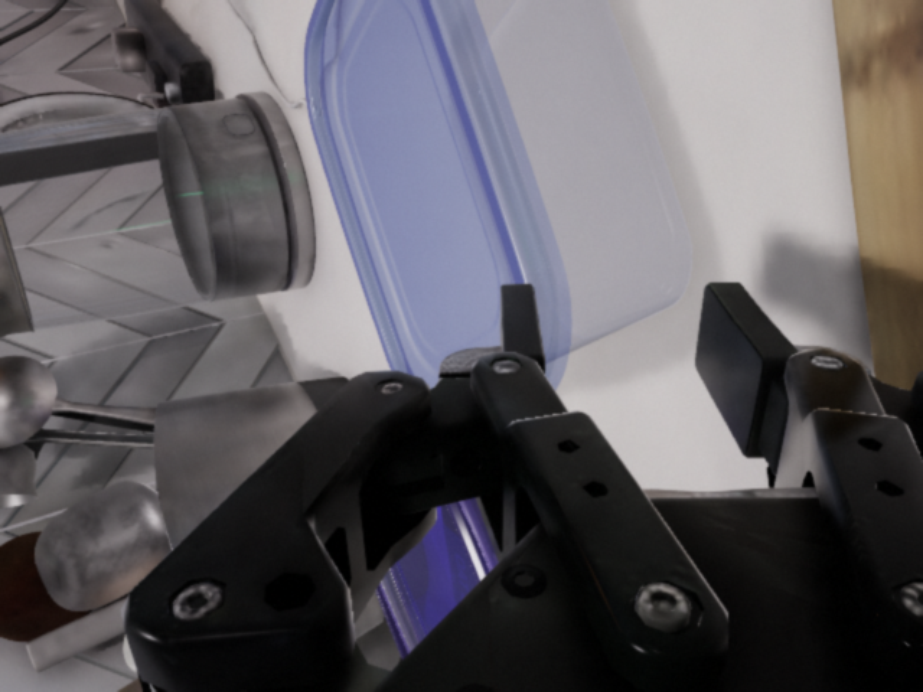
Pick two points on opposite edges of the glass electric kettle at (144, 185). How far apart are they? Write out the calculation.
Actual size ≈ 15.1 cm
Edges: (144, 103), (144, 313)
Size in pixels = 313 - 103 = 210 px
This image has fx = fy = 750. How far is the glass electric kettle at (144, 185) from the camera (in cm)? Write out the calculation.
Distance = focal length · actual size / size in pixels = 750 · 15.1 / 210 = 53.9 cm
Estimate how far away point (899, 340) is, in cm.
17.9
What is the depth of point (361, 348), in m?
0.53
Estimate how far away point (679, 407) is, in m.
0.26
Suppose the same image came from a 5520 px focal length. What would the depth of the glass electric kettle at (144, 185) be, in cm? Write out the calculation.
Distance = focal length · actual size / size in pixels = 5520 · 15.1 / 210 = 396.9 cm
